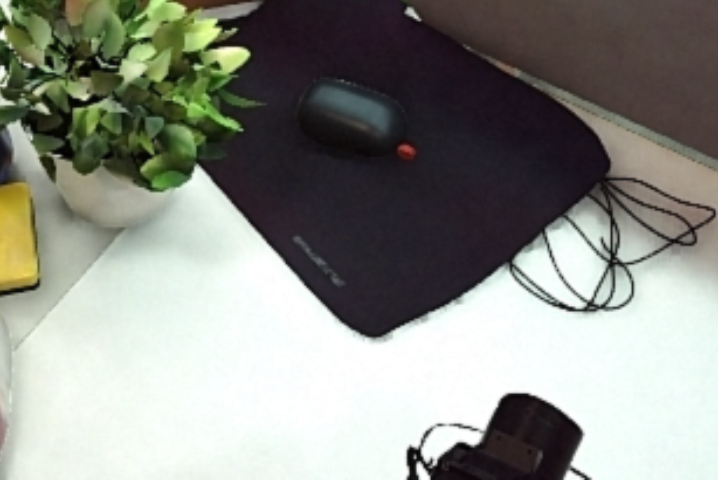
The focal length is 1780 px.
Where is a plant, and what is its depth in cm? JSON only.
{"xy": [94, 73], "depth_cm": 147.7}
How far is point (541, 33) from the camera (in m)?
1.66
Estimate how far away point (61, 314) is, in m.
1.63
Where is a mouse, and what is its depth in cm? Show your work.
Pixel: (361, 120)
Edges: (299, 101), (404, 136)
Size in the image = sqrt((404 - 299)^2 + (136 - 101)^2) = 111 px
True size: about 10.5 cm
Distance from the camera = focal length * true size / size in the image = 1780 * 10.5 / 111 = 168.4 cm
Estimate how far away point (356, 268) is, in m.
1.61
